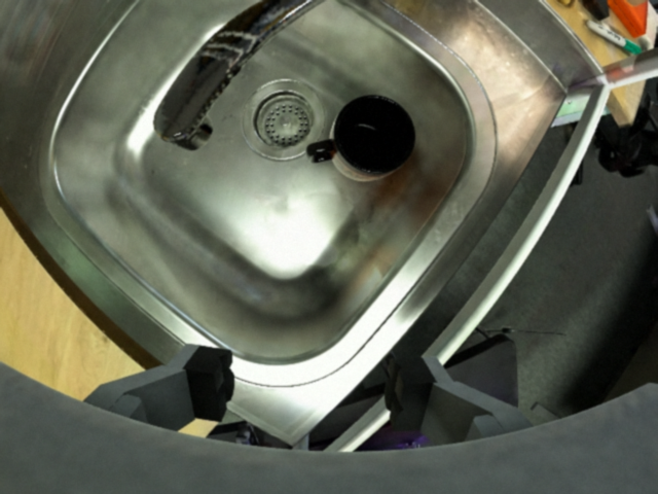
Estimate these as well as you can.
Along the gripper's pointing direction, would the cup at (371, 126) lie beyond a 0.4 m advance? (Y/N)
N

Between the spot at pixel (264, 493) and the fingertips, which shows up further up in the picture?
the fingertips

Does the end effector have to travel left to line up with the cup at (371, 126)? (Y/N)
N

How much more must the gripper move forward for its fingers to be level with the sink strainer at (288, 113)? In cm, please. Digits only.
35.8

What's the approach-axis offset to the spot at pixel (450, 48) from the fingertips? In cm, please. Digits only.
18.1

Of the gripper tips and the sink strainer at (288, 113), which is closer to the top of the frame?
the sink strainer at (288, 113)

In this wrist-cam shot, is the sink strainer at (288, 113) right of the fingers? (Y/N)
N

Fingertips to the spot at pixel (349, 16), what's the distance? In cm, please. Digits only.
31.7

